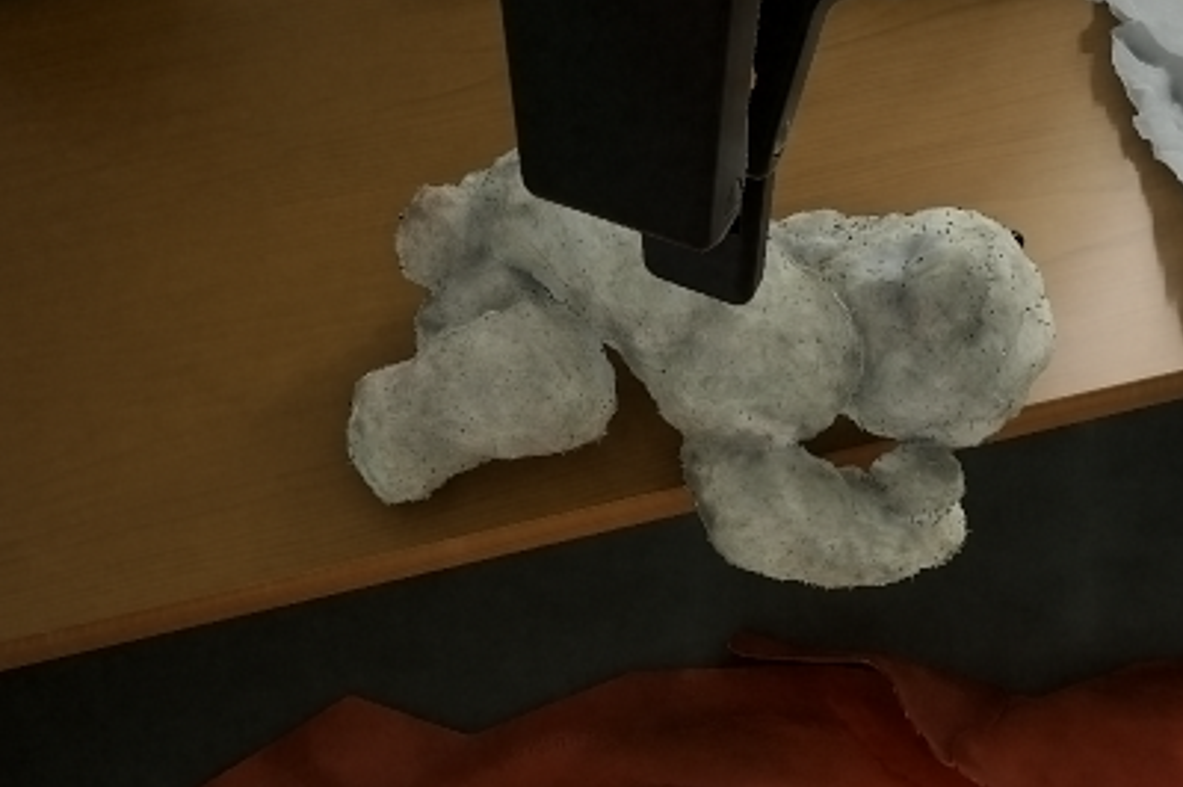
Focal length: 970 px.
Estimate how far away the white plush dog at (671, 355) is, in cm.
25.9
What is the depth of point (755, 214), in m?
0.154
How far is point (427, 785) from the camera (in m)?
0.455
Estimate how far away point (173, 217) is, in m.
0.344
